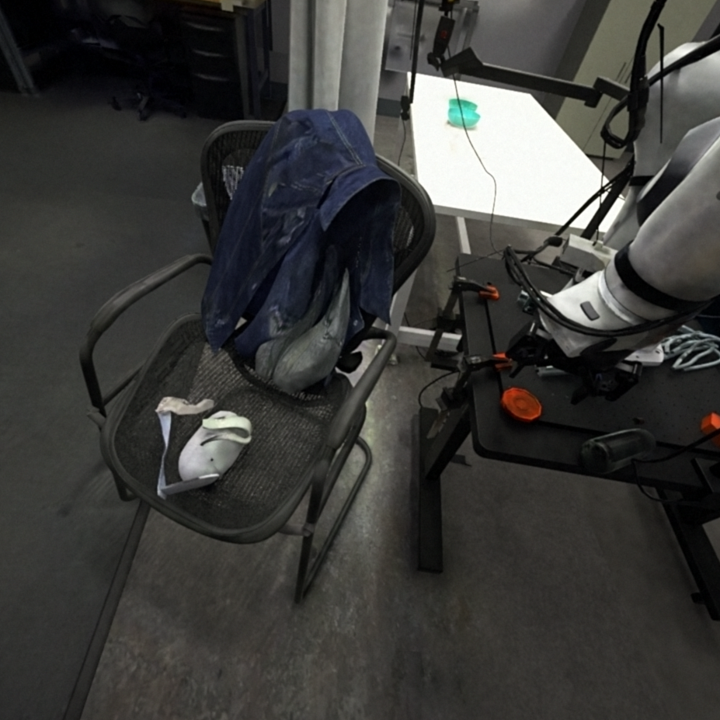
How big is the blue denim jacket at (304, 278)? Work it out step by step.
True span ~ 56.2 cm
Endpoints: (276, 385), (350, 111)
Span in the image = sqrt((350 - 276)**2 + (385 - 111)**2) = 284 px
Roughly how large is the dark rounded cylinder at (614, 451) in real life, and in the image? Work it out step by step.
True span ~ 11.4 cm
Endpoints: (581, 461), (654, 440)
Span in the image = sqrt((654 - 581)**2 + (461 - 440)**2) = 76 px
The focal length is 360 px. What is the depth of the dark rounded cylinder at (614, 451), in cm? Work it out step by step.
Distance = focal length * true span / span in the image = 360 * 11.4 / 76 = 54.0 cm
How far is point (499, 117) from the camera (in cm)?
179.1
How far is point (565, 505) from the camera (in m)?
1.34
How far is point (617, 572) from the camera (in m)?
1.21
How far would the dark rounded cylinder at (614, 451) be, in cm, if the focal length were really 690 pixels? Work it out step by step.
Distance = focal length * true span / span in the image = 690 * 11.4 / 76 = 103.5 cm
